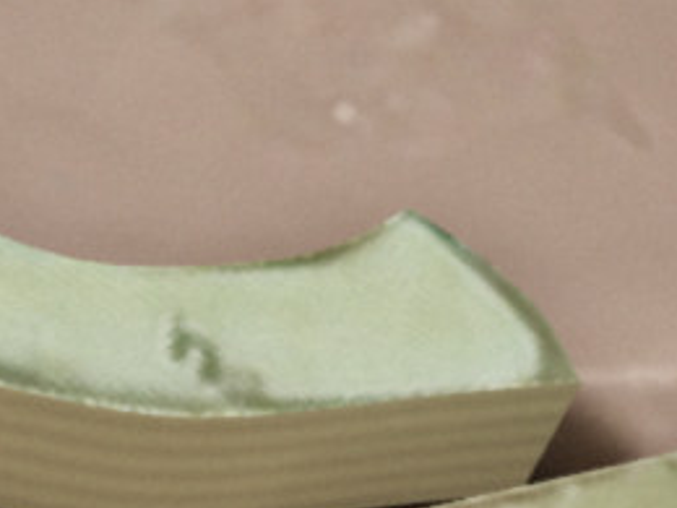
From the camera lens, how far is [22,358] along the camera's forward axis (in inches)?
13.63

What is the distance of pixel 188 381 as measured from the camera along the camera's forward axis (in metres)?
0.35

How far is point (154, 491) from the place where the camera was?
35.7 centimetres

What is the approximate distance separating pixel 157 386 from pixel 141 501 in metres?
0.01

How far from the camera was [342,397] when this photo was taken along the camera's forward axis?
35.3 centimetres

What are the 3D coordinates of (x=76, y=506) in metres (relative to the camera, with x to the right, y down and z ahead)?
(-0.024, 0.024, 0.358)

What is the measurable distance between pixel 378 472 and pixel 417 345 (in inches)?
0.56

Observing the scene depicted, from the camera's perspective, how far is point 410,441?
362mm

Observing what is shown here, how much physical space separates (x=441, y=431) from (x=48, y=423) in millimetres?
39

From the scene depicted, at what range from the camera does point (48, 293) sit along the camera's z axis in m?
0.35

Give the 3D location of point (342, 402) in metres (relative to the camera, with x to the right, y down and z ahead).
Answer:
(0.000, 0.014, 0.353)

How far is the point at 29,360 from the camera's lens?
346 mm

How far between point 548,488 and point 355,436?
1.9 cm

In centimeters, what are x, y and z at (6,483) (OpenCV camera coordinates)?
(-3.1, 2.1, 35.6)

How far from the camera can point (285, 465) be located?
0.36m

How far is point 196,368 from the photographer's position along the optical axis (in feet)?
1.15
